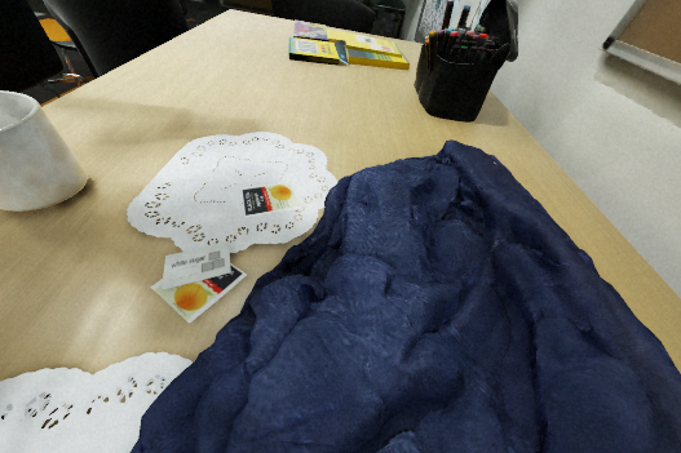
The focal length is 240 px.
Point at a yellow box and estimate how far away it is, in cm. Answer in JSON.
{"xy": [335, 49], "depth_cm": 72.4}
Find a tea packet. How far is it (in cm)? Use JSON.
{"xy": [255, 204], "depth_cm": 30.1}
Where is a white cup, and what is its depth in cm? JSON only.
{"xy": [25, 158], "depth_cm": 22.2}
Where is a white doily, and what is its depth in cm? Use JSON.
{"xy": [231, 212], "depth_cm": 28.9}
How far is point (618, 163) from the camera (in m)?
0.427
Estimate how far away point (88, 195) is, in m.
0.277
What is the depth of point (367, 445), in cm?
16.7
